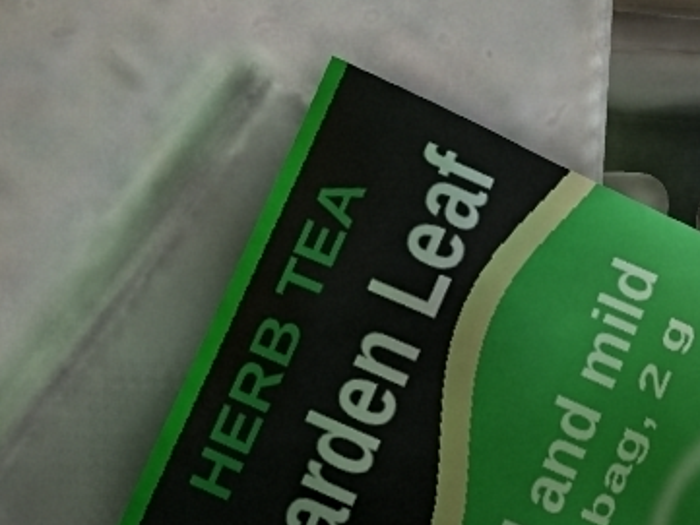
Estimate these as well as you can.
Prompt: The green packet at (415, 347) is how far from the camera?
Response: Roughly 6.7 inches.

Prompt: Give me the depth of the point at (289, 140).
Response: Somewhere near 6.9 inches.

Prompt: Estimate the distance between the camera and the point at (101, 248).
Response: 6.9 inches, roughly.

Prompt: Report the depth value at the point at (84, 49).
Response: 7.0 inches, roughly.

